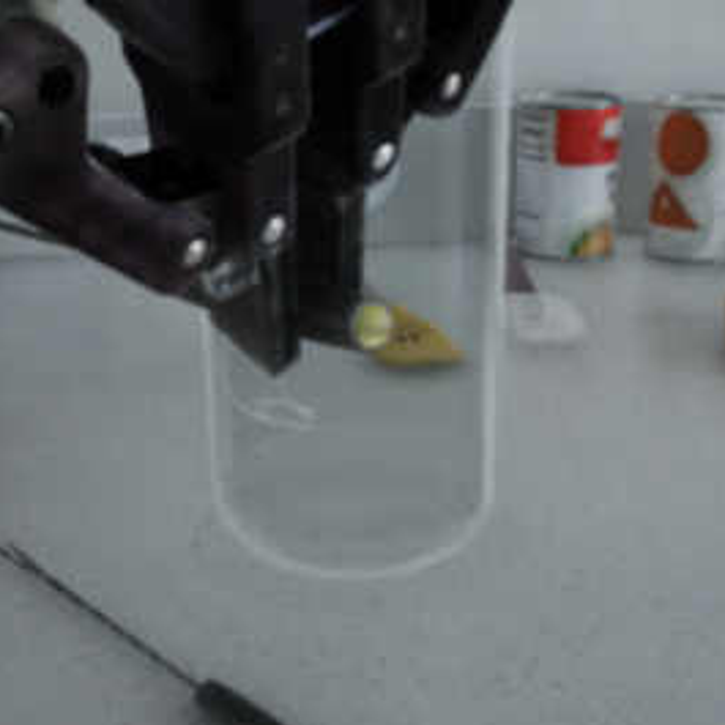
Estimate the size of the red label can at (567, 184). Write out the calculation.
Actual size ~ 12.6 cm
Edge pixels: (563, 259), (572, 93)
Size in the image = sqrt((572 - 563)**2 + (259 - 93)**2) = 166 px
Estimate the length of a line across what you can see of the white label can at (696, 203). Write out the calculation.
Actual size ~ 12.5 cm
Edge pixels: (691, 264), (705, 96)
Size in the image = sqrt((705 - 691)**2 + (264 - 96)**2) = 169 px
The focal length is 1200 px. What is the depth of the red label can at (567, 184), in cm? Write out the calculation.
Distance from the camera = focal length * actual size / size in the image = 1200 * 12.6 / 166 = 91.1 cm
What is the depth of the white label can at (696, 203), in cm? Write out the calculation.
Distance from the camera = focal length * actual size / size in the image = 1200 * 12.5 / 169 = 88.8 cm
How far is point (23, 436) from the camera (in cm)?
59.3
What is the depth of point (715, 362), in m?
0.68
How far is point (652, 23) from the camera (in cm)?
91.8
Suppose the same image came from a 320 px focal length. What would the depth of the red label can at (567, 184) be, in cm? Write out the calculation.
Distance from the camera = focal length * actual size / size in the image = 320 * 12.6 / 166 = 24.3 cm
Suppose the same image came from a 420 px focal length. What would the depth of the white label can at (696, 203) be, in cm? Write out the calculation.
Distance from the camera = focal length * actual size / size in the image = 420 * 12.5 / 169 = 31.1 cm
